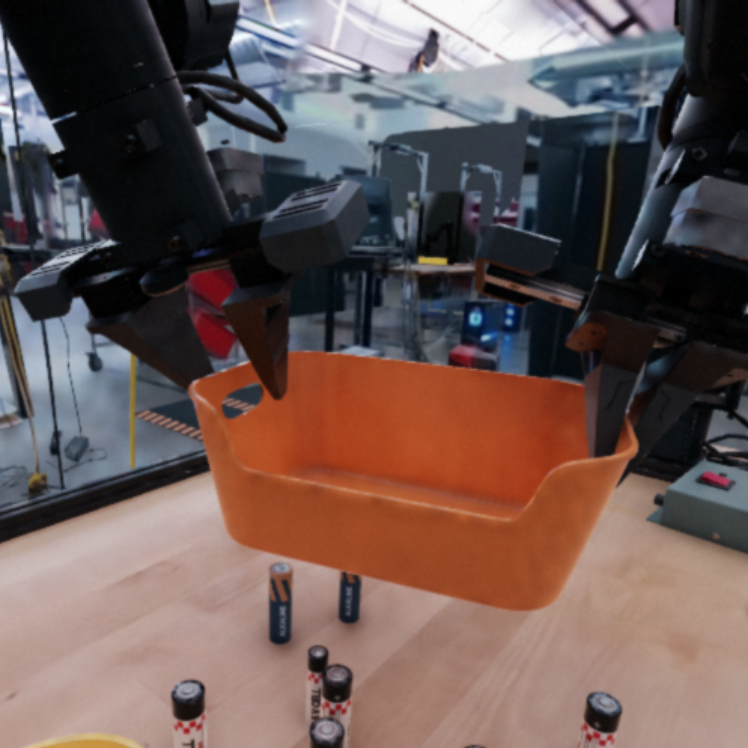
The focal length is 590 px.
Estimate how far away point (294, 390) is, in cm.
38.6
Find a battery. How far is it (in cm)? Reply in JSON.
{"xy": [184, 736], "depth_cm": 25.0}
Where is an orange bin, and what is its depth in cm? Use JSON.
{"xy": [500, 532], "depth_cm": 23.9}
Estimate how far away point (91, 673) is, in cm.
32.7
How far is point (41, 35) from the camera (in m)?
0.218
